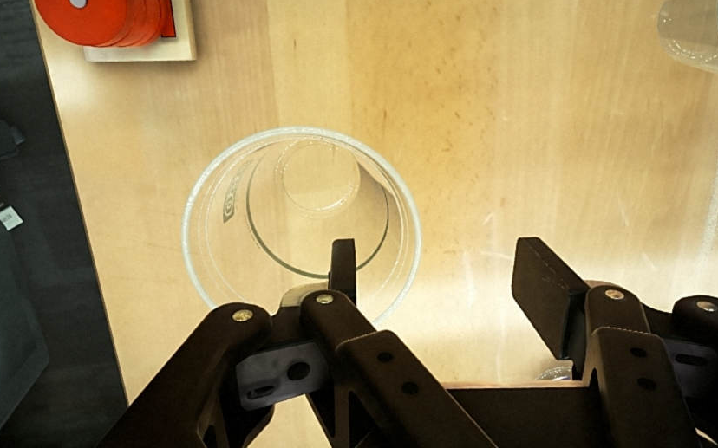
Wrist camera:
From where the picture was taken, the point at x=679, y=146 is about 29.3 cm away.
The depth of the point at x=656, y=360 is 8.4 cm.
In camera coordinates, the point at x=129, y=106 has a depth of 27.5 cm.
